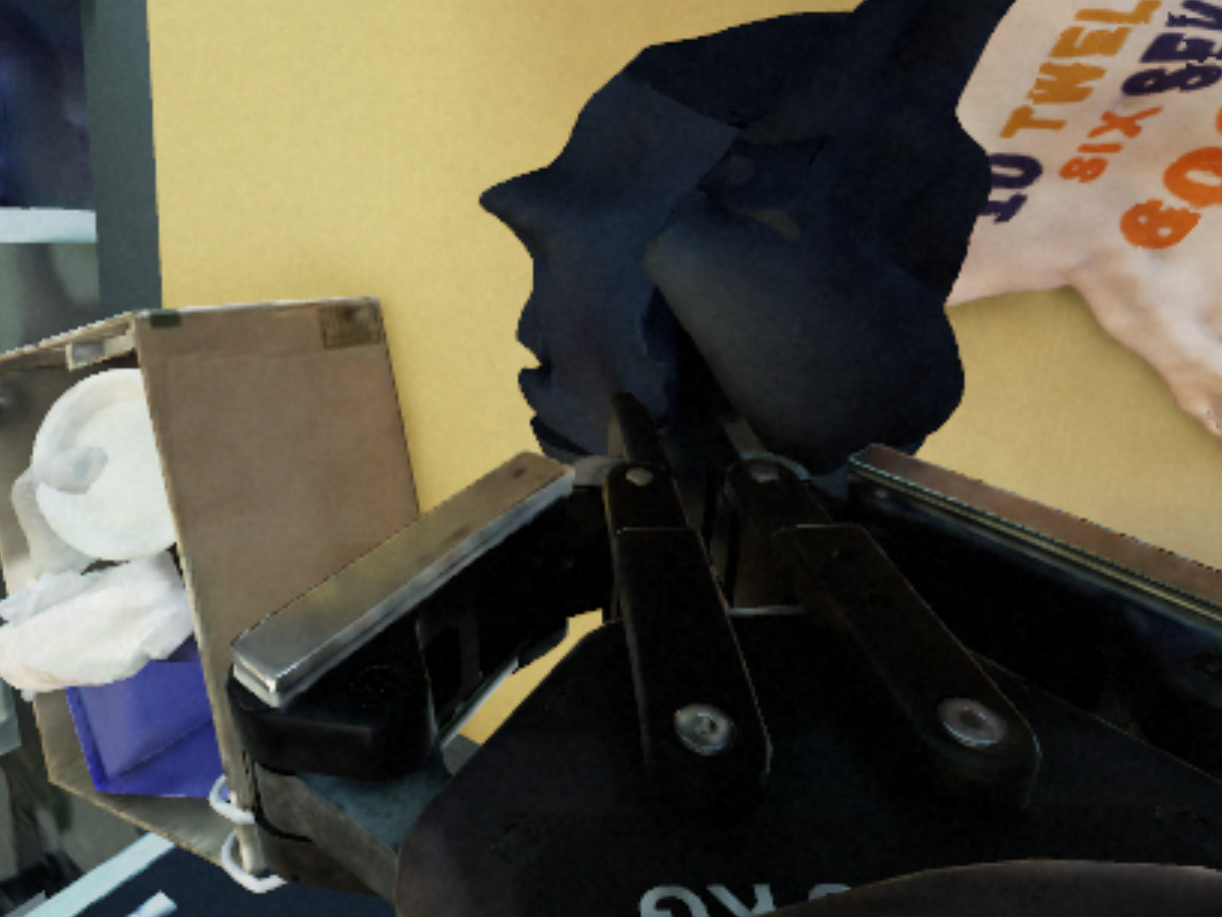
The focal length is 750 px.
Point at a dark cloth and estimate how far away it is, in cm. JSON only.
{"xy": [750, 217], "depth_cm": 15.2}
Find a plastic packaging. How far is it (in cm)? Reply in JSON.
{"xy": [79, 474], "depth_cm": 68.8}
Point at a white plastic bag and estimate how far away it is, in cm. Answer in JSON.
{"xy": [100, 651], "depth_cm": 64.0}
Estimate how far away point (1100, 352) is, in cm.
45.9
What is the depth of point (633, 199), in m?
0.20
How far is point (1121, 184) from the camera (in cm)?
43.4
